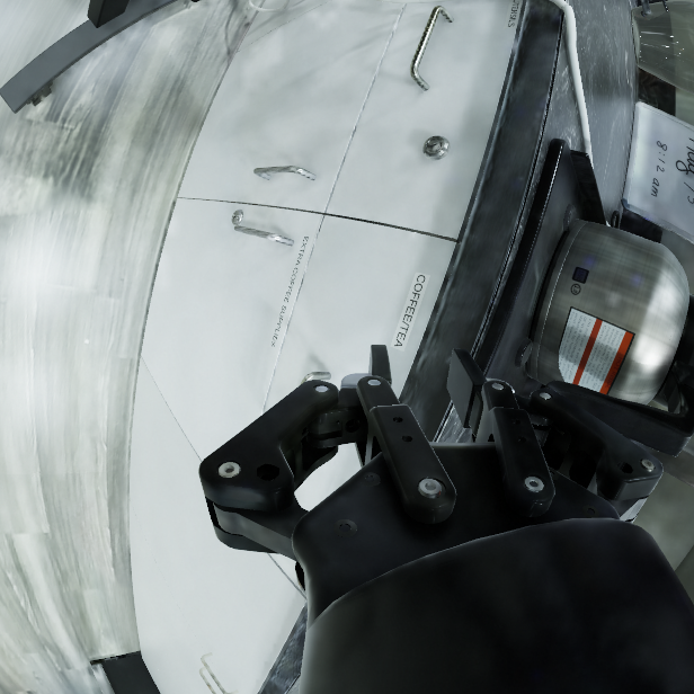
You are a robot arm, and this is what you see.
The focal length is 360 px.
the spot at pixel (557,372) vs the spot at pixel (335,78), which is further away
Looks like the spot at pixel (335,78).

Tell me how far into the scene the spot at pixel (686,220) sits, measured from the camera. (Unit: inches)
I'd say 17.8 inches.

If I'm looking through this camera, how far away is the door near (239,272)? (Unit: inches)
The depth is 18.4 inches.

